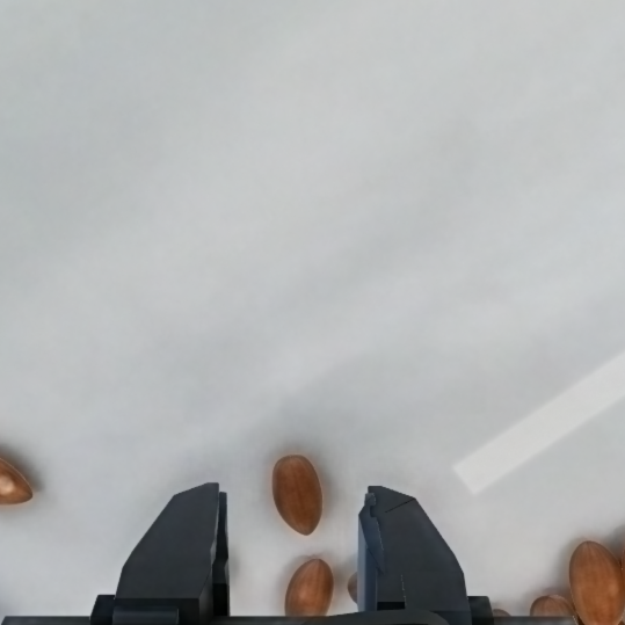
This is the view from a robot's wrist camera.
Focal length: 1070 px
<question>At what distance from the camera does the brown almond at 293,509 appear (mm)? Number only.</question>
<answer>236</answer>
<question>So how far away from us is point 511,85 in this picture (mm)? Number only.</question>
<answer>214</answer>
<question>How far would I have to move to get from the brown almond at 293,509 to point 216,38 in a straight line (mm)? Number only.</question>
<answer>101</answer>
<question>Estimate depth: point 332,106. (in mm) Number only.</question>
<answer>216</answer>
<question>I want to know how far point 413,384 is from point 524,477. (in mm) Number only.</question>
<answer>34</answer>
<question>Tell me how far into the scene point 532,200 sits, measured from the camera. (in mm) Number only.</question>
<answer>221</answer>
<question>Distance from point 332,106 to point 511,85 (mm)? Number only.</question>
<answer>36</answer>
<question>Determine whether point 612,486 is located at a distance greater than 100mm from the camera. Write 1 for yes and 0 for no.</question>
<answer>1</answer>
